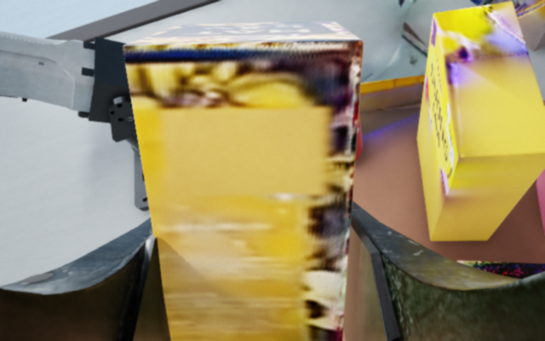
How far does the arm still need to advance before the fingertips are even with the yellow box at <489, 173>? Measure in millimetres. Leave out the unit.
51
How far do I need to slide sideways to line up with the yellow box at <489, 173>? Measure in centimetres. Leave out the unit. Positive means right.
13.2
